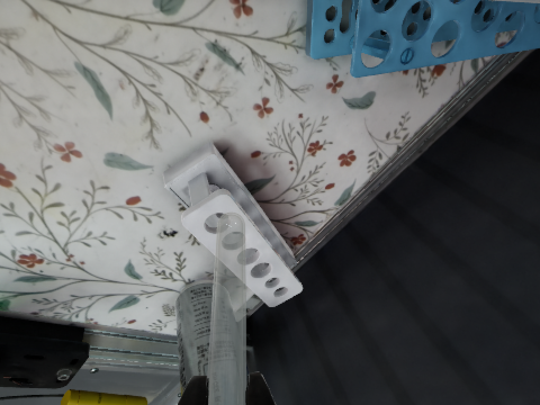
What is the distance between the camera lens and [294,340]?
368mm

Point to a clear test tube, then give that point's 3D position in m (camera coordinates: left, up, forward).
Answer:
(227,341), at (0.014, -0.044, 0.091)

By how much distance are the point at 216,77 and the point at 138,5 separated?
55 mm

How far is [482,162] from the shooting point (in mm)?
301

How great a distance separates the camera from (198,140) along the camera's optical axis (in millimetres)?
201

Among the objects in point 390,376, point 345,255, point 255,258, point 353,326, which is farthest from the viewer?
point 345,255

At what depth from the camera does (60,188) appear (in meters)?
0.188

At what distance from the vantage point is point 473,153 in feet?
1.019

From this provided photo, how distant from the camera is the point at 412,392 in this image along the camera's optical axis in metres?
0.260

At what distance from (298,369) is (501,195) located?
280 millimetres

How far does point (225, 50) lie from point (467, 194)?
26.7 centimetres

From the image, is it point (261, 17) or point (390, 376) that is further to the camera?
point (390, 376)

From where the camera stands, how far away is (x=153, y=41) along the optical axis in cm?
15.8

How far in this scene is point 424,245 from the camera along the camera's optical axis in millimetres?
305

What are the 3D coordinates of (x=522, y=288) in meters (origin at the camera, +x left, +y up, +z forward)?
(-0.195, -0.067, 0.240)

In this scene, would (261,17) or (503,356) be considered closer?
(261,17)

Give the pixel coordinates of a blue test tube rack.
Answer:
(461, 25)

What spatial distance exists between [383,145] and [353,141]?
32 mm

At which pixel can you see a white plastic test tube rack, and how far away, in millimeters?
(199, 189), 186 millimeters

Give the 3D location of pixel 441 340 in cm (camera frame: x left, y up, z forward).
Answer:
(-14.7, -12.0, 26.2)
